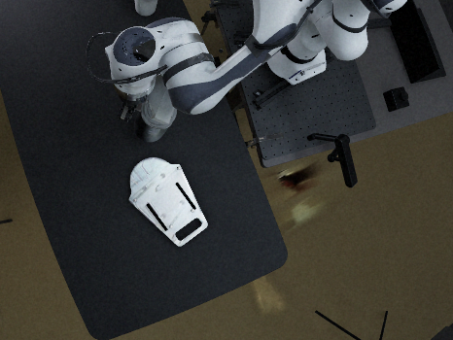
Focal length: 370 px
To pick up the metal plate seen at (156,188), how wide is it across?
I'd estimate 16.8 cm.
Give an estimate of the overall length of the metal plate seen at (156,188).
It comes to about 28.0 cm.
